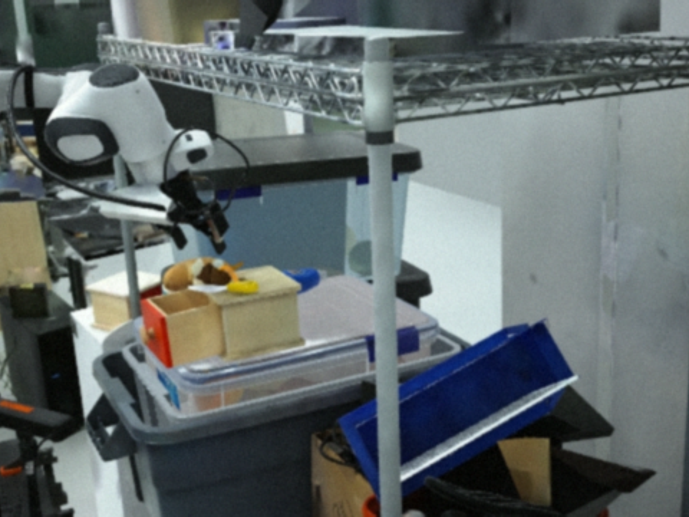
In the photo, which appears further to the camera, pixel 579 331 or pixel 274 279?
pixel 579 331

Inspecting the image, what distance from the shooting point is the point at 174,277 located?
172.5 centimetres

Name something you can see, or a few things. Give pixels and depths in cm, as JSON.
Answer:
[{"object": "wooden box", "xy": [269, 325], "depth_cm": 157.4}, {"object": "clear storage box", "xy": [342, 364], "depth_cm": 160.9}, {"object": "brown toy bear", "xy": [220, 279], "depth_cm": 157.5}, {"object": "plastic tub", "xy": [155, 415], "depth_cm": 177.6}]

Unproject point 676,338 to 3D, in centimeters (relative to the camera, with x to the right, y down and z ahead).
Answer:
(77.7, 18.6, 217.4)

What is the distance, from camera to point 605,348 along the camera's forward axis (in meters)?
2.404

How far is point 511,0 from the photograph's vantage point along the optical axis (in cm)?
110.4

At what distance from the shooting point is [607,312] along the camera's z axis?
2371 mm

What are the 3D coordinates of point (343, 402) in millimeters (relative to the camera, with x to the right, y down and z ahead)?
(-1, 248, 1602)

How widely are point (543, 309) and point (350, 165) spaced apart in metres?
0.899

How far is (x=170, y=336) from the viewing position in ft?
4.953

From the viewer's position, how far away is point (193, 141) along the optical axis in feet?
4.688

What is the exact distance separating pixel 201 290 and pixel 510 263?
1.361 m

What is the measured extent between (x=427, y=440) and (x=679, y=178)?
100.3cm

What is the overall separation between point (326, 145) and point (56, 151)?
891 mm

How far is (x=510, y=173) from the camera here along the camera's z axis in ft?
8.667

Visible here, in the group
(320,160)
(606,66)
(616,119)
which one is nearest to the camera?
(606,66)

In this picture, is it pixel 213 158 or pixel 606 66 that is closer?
pixel 606 66

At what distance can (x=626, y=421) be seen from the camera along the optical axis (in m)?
2.381
